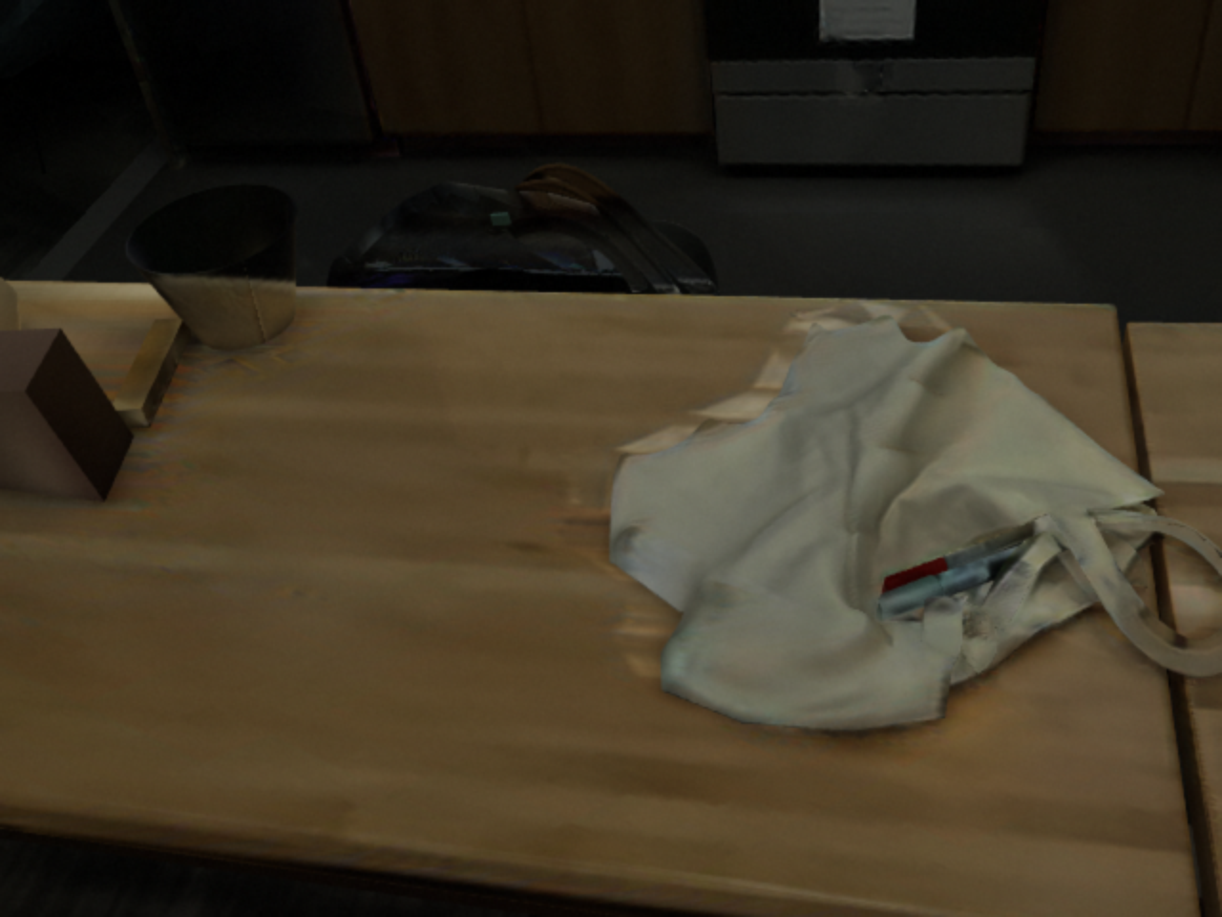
| the round tapered container at (x=214, y=264) physical width | 0.14 m |
| farther from viewpoint the marker at (x=974, y=575) vs the long flat box at (x=147, y=375) | The long flat box |
| depth order the round tapered container at (x=214, y=264) vs the white cloth bag at (x=770, y=635) - farther | The round tapered container |
